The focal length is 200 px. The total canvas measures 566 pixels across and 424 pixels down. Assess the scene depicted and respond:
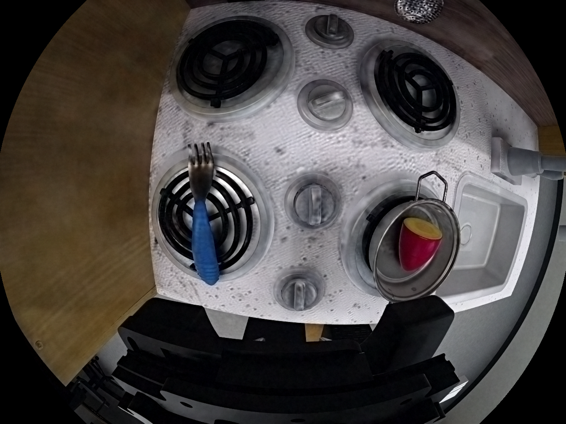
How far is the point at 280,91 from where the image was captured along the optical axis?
0.16 metres

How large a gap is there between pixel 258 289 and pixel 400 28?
0.36 m

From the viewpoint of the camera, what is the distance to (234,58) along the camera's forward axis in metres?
0.15

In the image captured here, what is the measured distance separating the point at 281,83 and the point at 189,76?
0.09 m

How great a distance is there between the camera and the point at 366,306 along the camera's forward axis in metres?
0.20

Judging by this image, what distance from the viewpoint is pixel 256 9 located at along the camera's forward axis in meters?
0.14

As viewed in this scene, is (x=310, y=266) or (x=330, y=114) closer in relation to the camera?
(x=330, y=114)

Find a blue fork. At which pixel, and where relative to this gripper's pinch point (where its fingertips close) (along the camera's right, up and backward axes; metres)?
(202, 181), offset (-0.077, 0.129, -0.029)

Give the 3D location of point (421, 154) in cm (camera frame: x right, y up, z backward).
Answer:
(14.6, 6.1, -17.0)

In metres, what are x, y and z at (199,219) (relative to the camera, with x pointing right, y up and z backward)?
(-0.069, -0.006, -0.155)

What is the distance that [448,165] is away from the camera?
0.556ft

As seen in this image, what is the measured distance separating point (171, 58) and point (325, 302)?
1.098ft

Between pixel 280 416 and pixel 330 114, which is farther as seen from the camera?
pixel 330 114

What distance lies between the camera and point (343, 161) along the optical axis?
176 millimetres

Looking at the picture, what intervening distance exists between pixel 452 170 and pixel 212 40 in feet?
0.97

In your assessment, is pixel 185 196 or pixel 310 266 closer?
pixel 185 196

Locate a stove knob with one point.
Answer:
(315,207)

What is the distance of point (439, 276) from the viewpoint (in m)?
0.15

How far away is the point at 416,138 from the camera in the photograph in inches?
6.14
